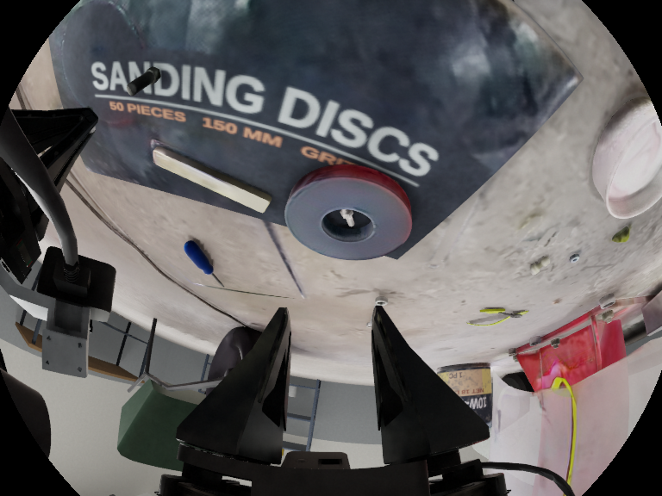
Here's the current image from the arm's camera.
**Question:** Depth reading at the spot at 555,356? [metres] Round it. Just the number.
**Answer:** 0.46

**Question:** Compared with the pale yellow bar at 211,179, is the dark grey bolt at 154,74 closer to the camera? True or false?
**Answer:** true

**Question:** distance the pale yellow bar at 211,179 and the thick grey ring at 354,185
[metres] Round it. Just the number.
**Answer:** 0.11

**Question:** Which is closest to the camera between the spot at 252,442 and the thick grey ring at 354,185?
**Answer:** spot at 252,442

